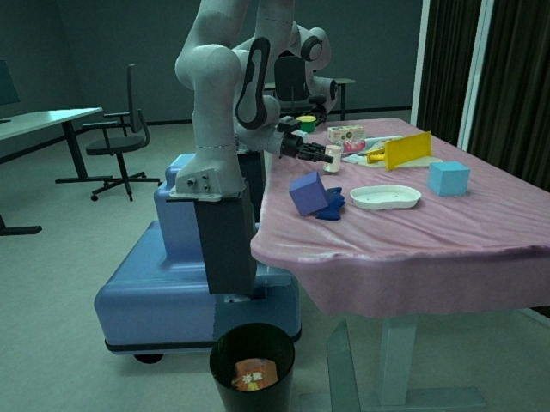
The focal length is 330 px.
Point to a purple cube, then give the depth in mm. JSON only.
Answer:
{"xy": [308, 191], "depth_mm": 756}

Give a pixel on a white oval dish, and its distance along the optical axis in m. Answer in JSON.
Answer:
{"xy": [369, 194], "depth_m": 0.873}

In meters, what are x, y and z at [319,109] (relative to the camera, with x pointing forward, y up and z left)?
(1.723, 0.506, -0.232)

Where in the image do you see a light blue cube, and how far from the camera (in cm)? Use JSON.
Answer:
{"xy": [455, 183], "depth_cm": 83.0}

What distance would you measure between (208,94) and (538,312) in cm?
156.9

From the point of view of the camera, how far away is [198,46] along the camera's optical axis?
831 millimetres

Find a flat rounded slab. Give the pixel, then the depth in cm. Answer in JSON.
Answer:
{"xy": [423, 160], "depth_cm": 111.3}

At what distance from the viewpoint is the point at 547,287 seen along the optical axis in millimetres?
652

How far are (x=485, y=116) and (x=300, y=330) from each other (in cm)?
117.7

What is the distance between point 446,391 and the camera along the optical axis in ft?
3.602

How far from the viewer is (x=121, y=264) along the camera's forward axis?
1302 millimetres

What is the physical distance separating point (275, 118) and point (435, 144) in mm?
680

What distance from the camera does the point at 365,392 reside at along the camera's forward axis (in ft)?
3.649

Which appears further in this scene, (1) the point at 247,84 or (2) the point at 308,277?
(1) the point at 247,84

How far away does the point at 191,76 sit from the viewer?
0.811 m

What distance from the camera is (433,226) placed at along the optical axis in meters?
0.704

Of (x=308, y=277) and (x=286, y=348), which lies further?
(x=286, y=348)

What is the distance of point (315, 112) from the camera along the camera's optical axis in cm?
174.0

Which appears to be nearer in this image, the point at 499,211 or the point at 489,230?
the point at 489,230

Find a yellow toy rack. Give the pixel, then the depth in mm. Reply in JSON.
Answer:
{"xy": [396, 154], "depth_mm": 1070}

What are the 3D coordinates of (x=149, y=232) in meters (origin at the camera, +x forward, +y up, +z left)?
(1.541, -0.123, 0.586)

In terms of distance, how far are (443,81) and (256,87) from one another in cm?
164.7
